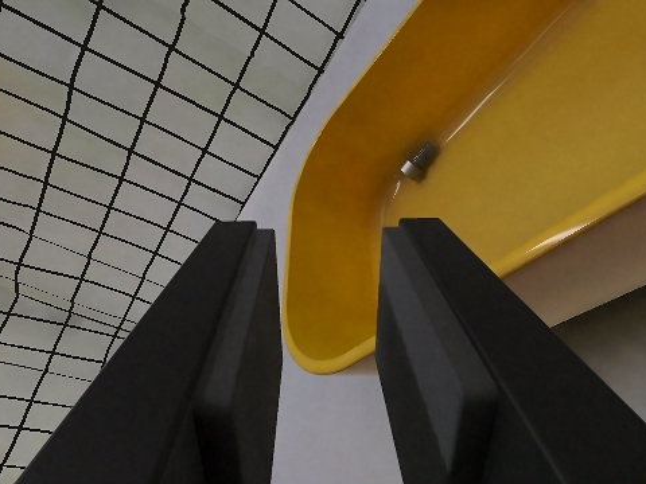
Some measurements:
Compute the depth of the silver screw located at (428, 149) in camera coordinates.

23 cm.

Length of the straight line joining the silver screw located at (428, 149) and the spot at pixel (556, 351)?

21 cm.

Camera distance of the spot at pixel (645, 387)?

11 cm.

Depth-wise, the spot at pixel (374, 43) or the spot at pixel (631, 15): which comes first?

The spot at pixel (631, 15).

